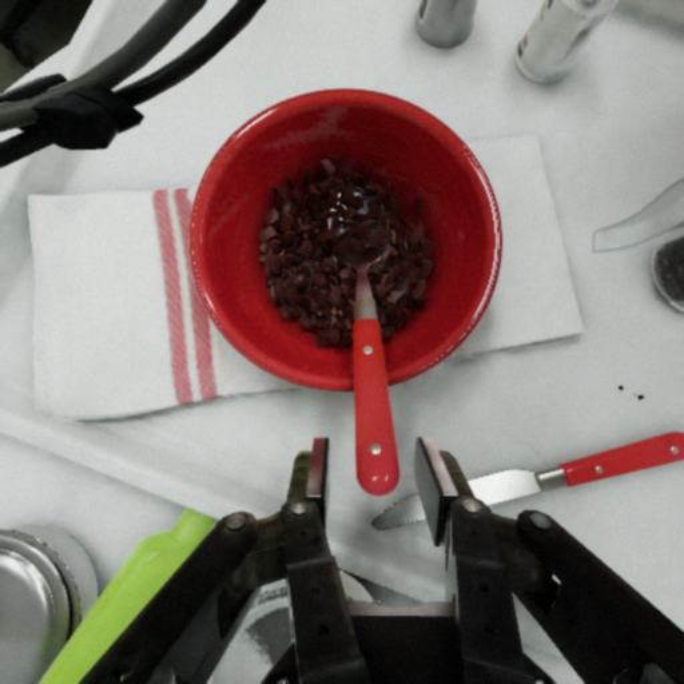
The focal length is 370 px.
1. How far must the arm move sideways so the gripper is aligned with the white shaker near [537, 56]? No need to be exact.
Right by 12 cm
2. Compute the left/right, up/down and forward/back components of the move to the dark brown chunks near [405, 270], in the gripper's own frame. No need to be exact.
Right by 3 cm / up by 7 cm / forward by 9 cm
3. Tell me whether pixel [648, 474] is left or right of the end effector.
Right
